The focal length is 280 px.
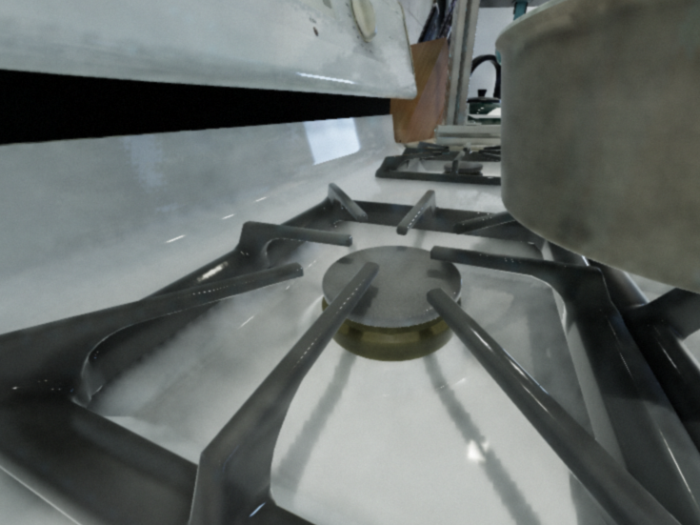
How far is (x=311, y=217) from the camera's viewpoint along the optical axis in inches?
10.29

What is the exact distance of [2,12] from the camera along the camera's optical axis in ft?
0.378

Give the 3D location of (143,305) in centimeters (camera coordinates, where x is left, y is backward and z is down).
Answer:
(7.6, -11.6, 1.7)

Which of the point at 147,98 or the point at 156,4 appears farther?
the point at 147,98

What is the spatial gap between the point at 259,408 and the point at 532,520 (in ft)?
0.319

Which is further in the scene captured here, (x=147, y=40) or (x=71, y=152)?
(x=71, y=152)

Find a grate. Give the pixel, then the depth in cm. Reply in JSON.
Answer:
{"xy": [390, 167], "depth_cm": 42.4}

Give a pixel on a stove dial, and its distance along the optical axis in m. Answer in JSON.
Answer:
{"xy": [362, 10], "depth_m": 0.373}

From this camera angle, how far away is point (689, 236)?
4.9 centimetres

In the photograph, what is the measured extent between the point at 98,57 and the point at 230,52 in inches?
3.11

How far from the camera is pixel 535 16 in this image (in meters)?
0.063

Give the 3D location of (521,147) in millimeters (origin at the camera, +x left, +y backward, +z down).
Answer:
(-54, -82, -35)

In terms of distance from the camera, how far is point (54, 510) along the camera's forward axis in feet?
0.269

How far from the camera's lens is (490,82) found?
1.141 meters

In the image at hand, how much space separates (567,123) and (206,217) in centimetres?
25.3

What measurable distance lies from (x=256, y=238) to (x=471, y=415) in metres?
0.159

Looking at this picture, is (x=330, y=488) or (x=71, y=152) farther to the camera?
(x=71, y=152)

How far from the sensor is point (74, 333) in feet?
0.360

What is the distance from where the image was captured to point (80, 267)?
18.4 centimetres
